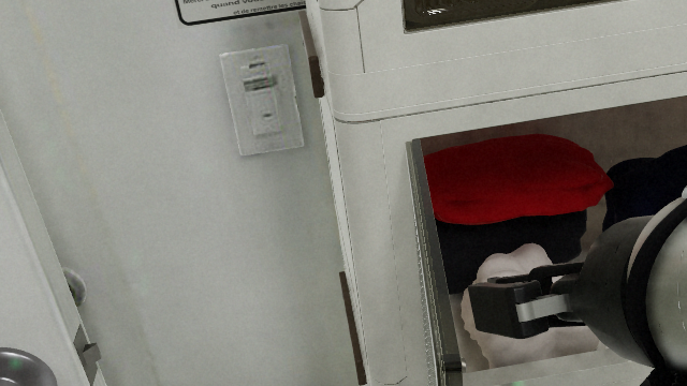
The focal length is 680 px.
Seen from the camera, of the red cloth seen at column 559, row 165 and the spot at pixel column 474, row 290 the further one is the red cloth seen at column 559, row 165.
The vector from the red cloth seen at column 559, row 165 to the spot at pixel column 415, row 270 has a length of 22 cm.
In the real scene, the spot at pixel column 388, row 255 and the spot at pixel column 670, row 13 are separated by 21 cm, point to point.
